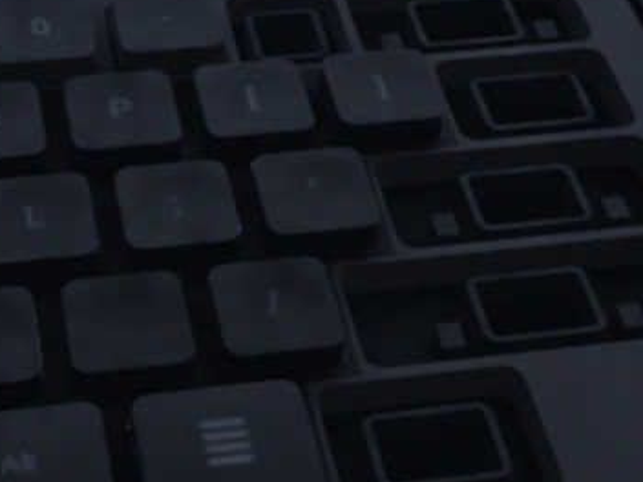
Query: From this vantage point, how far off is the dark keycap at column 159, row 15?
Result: ~25.1 centimetres.
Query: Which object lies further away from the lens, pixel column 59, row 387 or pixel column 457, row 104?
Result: Pixel column 457, row 104.
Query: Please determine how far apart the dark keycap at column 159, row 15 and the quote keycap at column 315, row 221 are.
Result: ~4.7 centimetres.
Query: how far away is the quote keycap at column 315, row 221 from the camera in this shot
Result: ~22.5 centimetres.
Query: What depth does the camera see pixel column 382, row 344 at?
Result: ~22.5 centimetres.
